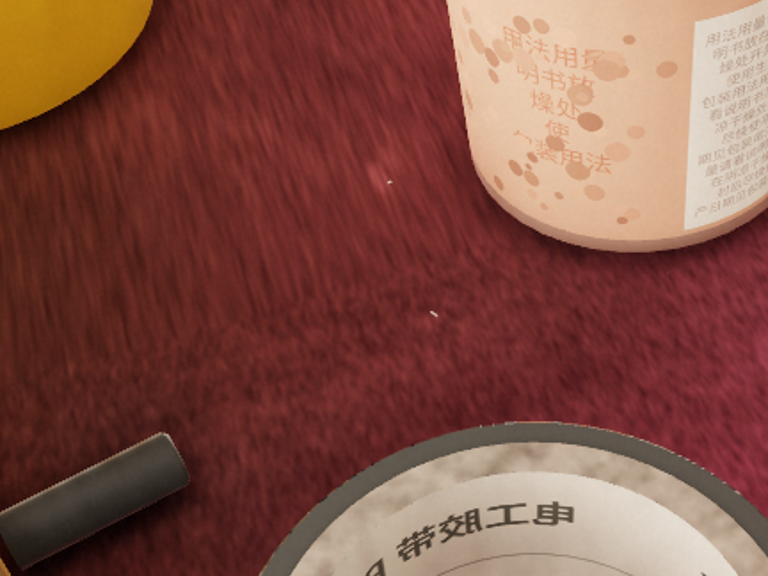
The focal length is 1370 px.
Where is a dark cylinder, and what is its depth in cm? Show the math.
Location: (50, 509)
Edge pixels: (5, 544), (180, 456)
Size in pixels = √((180 - 5)² + (544 - 456)²) = 196 px
Real size ≈ 3.6 cm
Depth = focal length · real size / size in pixels = 1370 · 3.6 / 196 = 25.2 cm
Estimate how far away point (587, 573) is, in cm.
15.3
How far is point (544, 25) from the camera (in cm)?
26.6
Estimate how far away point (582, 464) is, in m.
0.140
